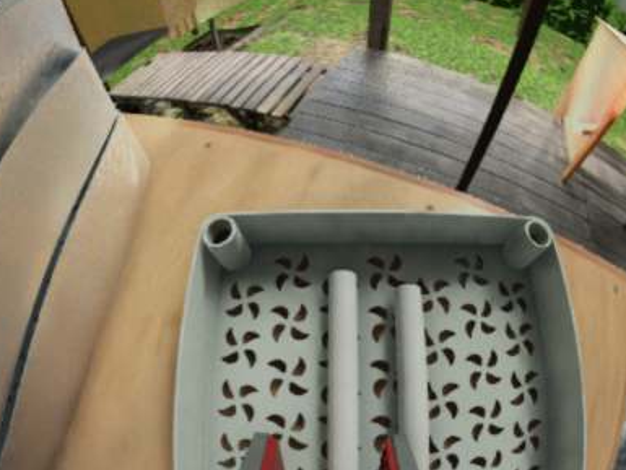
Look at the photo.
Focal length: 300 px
Tell me the distance between the camera and the spot at pixel (72,304).
11.4 centimetres

Is it the white shelf panel at (247,239) or the white tube at (347,337) that's closer to the camera?
the white tube

I wonder if the spot at pixel (96,314) is further away from the camera than the spot at pixel (148,165). (yes/no)
no

What is the Euclidean distance between the white shelf panel at (247,239) and the spot at pixel (415,332)?
9.0 centimetres

